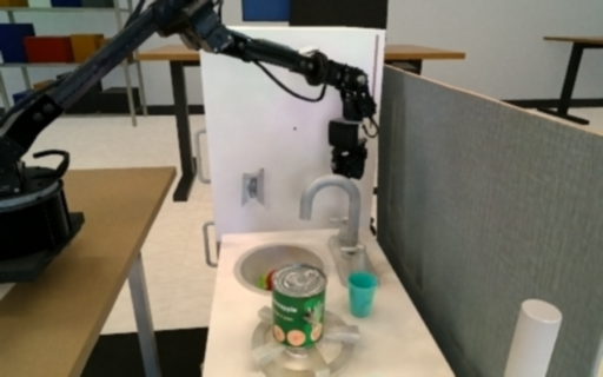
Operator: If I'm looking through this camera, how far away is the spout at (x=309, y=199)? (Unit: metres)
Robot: About 0.637 metres from the camera.
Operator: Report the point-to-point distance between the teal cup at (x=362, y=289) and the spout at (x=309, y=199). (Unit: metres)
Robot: The distance is about 0.164 metres.
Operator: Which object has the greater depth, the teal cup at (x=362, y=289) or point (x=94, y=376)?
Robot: Point (x=94, y=376), I'd say.
